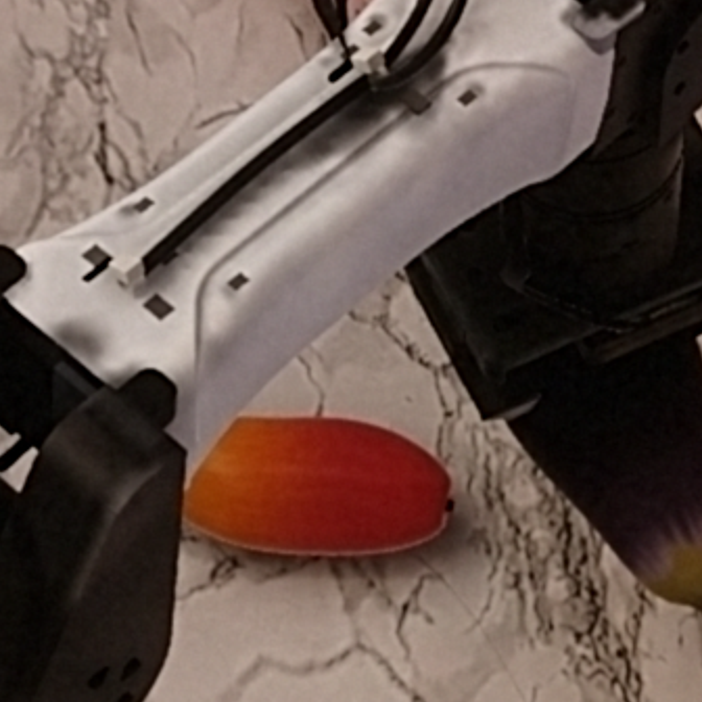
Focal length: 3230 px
* **distance between pixel <262, 537> and the red mango seen at <381, 510> (centimetres):** 4.5
* **depth of the red mango seen at <381, 510> (centimetres):** 118.3
* **viewer distance to pixel <583, 322> (centimetres):** 103.1
* **pixel <262, 537> range from camera (centimetres):** 119.0
* **distance from pixel <109, 343> to pixel <525, 542> (centimetres):** 45.9
* **pixel <109, 343> camera depth (centimetres):** 78.6
* **camera depth of pixel <138, 145> (centimetres):** 130.9
